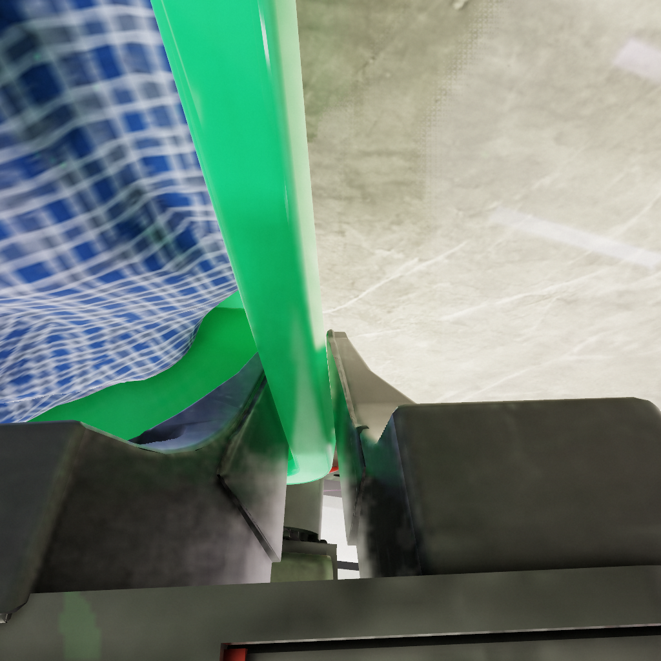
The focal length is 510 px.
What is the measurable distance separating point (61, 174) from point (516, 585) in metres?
0.078

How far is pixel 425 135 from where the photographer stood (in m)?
0.178

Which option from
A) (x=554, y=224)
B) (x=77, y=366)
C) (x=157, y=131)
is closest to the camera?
(x=157, y=131)

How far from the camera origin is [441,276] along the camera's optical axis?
0.241 meters

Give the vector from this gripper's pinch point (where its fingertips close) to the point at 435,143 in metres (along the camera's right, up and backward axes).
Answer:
(0.044, 0.065, -0.035)

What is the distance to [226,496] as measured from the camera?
7.8cm

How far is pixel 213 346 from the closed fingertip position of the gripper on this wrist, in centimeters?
4.9

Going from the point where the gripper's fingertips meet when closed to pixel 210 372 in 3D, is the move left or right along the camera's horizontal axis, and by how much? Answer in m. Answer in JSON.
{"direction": "left", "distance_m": 0.035}

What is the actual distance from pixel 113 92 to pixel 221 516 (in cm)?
6.4

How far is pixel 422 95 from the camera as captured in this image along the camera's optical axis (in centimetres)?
16.6

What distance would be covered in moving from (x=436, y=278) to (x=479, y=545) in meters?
0.218

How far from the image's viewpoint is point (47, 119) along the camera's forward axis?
0.229ft

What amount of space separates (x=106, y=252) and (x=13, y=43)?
0.033 m

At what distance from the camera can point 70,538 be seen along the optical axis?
0.113ft

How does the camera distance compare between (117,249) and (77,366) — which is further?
(77,366)

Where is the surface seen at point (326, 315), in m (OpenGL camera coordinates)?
(-0.002, 0.008, -0.272)

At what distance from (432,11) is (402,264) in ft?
0.358

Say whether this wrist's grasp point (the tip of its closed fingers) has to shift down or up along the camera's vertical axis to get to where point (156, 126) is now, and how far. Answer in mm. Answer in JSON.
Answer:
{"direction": "up", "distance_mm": 31}

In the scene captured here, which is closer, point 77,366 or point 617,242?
point 77,366

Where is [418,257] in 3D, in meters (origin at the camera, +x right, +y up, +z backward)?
(0.040, 0.033, -0.231)

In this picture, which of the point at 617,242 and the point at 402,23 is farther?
the point at 617,242

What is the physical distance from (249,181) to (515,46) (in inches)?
5.18

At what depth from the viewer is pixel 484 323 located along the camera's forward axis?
272mm

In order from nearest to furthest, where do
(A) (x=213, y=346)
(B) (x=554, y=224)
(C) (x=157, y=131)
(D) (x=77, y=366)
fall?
(C) (x=157, y=131) < (D) (x=77, y=366) < (A) (x=213, y=346) < (B) (x=554, y=224)

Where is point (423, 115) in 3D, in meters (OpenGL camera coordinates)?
(0.032, 0.073, -0.172)

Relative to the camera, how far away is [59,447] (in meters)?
0.035

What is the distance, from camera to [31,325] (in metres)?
0.105
